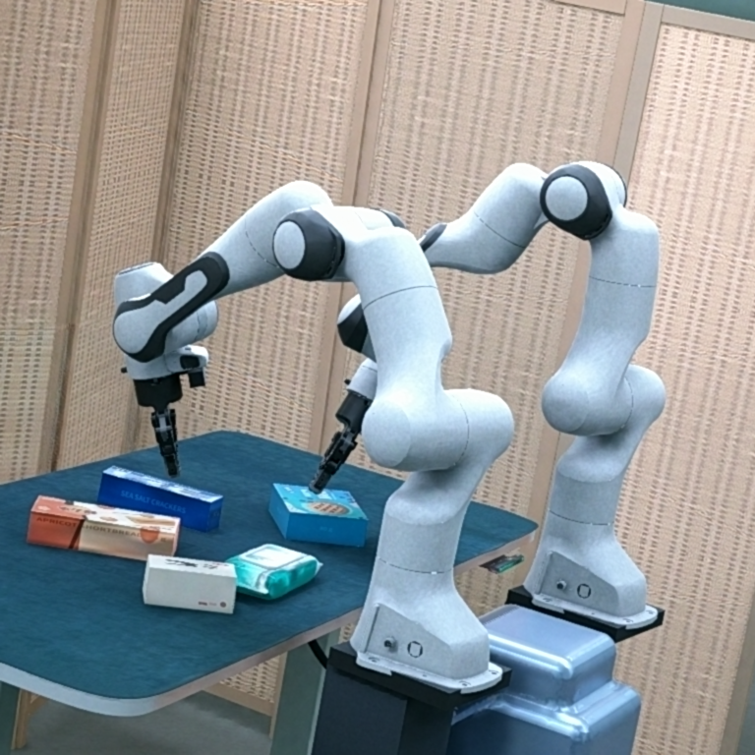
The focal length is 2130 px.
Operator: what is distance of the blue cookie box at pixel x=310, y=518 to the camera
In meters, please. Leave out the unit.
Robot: 3.56
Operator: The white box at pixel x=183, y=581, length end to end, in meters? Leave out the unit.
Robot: 0.13
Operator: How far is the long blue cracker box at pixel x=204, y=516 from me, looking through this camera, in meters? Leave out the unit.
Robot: 3.50
